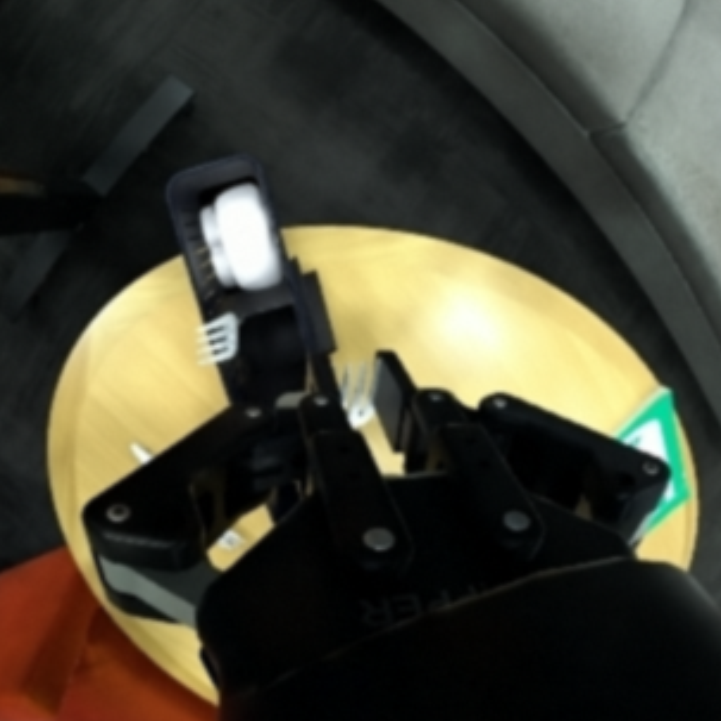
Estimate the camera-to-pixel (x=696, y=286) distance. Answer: 726 mm
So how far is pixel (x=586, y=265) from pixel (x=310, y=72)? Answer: 790 mm
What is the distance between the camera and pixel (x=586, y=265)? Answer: 1060 mm
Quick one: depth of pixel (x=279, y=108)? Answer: 817 mm
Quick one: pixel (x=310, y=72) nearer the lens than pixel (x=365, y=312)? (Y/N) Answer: N
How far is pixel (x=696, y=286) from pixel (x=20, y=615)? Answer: 1387 mm
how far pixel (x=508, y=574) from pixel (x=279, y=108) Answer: 933 mm
